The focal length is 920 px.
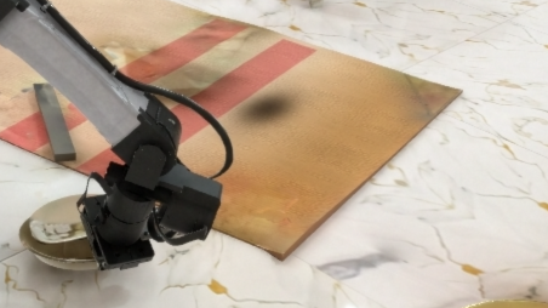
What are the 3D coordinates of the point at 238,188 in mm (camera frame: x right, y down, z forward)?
(-58, 56, 1492)

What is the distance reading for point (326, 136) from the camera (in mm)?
1681

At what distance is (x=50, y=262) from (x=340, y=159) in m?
0.582

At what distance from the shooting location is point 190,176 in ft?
3.601

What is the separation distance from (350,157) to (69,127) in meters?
0.492

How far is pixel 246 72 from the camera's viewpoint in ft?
6.182

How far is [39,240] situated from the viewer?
1.218m

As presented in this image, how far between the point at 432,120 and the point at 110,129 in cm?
90.8

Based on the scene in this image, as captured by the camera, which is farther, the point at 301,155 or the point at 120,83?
the point at 301,155

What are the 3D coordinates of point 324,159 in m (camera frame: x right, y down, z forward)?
(0.088, 0.010, 1.607)

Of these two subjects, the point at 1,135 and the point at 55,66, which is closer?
the point at 55,66

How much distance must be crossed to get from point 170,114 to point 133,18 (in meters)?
1.033

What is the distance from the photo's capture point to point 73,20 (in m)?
2.018

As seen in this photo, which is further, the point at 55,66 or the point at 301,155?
the point at 301,155

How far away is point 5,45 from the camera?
3.223 ft

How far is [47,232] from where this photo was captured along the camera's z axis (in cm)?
124.3

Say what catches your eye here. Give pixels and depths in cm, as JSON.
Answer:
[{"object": "dark bar", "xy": [60, 137], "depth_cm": 154.3}]

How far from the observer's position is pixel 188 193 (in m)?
1.081
